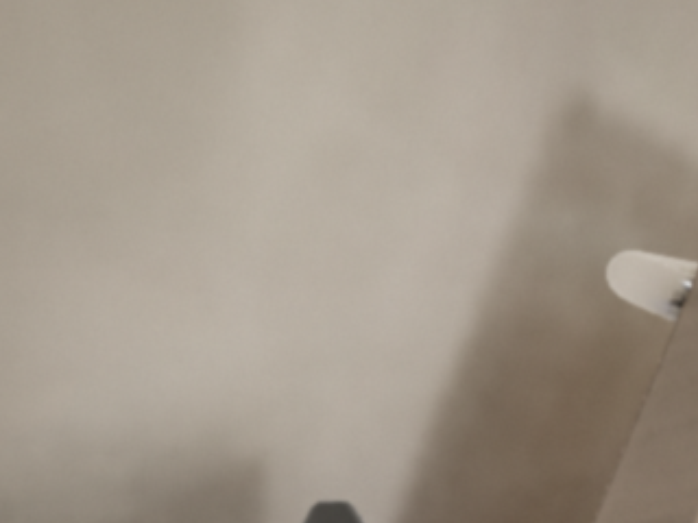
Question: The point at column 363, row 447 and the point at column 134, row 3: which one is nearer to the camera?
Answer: Looking at the point at column 363, row 447 and the point at column 134, row 3, what sits nearer the lens is the point at column 134, row 3.

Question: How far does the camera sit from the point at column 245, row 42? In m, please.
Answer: Measured from the camera, the point at column 245, row 42 is 0.09 m away.

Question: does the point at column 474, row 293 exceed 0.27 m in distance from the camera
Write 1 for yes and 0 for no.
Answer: 0

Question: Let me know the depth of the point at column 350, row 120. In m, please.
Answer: From where the picture was taken, the point at column 350, row 120 is about 0.11 m away.

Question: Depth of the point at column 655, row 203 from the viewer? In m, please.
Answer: The distance between the camera and the point at column 655, row 203 comes out to 0.21 m.

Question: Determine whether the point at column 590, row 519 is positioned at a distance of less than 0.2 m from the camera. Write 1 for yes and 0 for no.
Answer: 0

